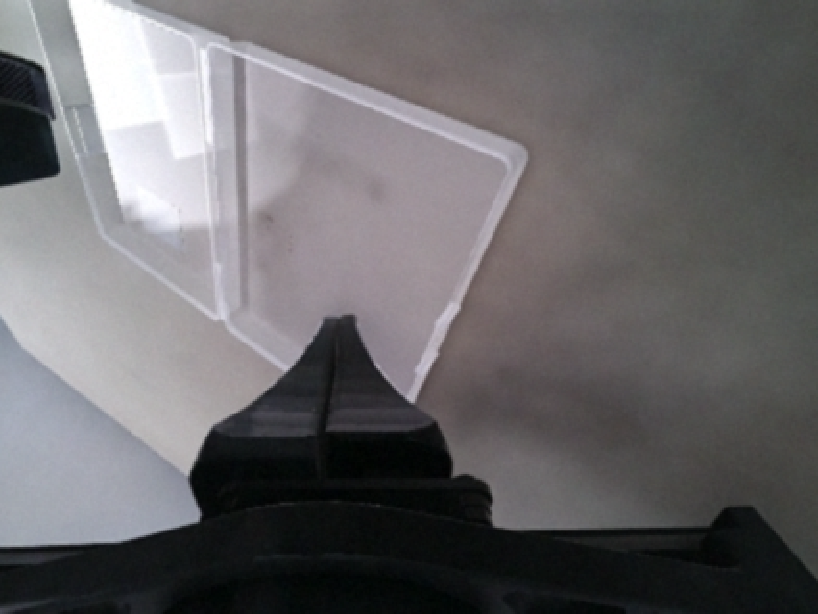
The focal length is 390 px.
* **side offset from the jaws to the clear case at column 212, row 194:** Left 1.7in
* **axial distance tip to the clear case at column 212, row 194:** 0.7in
* **tool tip to the spot at column 62, row 125 along axis:** 4.0in
